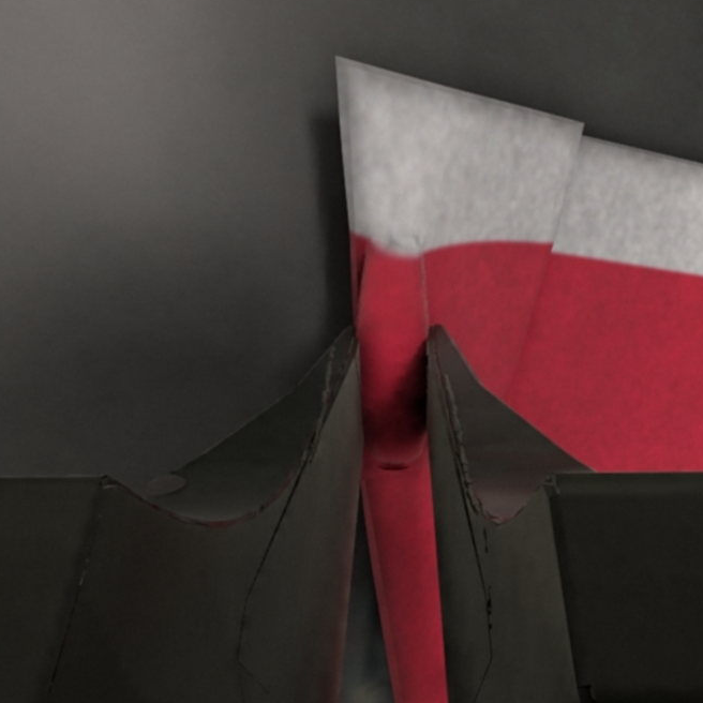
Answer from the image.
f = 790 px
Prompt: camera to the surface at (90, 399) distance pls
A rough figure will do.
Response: 0.16 m

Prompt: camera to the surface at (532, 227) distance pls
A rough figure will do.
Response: 0.17 m

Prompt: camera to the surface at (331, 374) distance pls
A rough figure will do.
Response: 0.12 m

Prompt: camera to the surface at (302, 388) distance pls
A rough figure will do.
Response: 0.11 m

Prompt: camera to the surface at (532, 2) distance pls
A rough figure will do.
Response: 0.17 m

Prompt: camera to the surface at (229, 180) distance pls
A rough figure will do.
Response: 0.16 m

